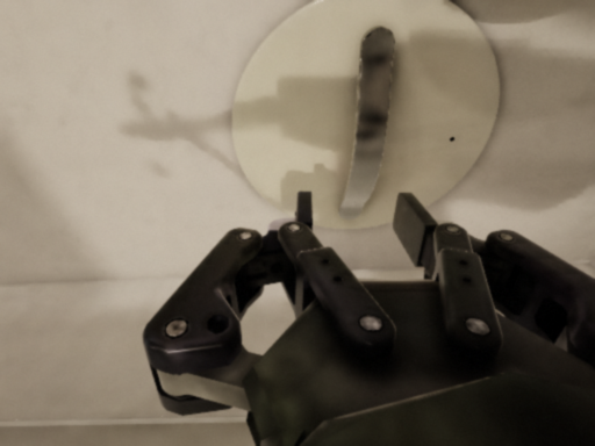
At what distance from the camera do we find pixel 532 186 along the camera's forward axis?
0.296m

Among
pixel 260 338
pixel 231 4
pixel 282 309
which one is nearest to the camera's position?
pixel 231 4

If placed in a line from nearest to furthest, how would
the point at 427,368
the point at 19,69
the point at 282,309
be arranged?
the point at 427,368 < the point at 19,69 < the point at 282,309

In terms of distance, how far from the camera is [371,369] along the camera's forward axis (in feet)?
0.243

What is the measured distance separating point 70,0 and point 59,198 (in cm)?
18.0

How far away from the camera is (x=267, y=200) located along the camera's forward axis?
301 mm

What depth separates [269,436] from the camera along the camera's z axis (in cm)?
6.4

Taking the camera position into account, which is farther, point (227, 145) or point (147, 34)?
point (227, 145)

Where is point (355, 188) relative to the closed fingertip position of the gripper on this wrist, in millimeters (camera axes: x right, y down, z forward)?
(15, -18, 80)

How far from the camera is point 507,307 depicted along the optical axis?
0.122 metres

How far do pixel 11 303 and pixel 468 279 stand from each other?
0.502 metres

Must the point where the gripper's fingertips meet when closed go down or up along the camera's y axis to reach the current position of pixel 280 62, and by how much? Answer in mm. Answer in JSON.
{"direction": "up", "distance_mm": 98}

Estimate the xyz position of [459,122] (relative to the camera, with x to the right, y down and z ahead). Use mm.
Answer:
(123, -76, 245)

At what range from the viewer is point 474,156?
0.874ft

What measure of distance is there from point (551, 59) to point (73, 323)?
50.3 cm

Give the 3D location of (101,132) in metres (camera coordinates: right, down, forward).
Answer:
(-0.156, -0.072, 0.258)

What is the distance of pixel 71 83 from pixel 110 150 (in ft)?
0.183

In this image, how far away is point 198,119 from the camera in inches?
9.81

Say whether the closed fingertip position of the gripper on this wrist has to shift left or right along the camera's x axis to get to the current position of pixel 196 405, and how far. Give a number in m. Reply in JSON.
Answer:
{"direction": "left", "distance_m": 0.057}

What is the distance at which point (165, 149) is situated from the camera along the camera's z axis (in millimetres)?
268

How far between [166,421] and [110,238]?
19.1 centimetres

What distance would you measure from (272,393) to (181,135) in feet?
0.771

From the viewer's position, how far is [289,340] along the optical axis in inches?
3.21

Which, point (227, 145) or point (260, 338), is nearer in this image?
point (227, 145)

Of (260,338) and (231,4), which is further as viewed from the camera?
(260,338)

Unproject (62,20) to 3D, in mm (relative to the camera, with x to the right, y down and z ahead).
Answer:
(-148, -127, 202)

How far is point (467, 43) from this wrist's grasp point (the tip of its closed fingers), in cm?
13.6
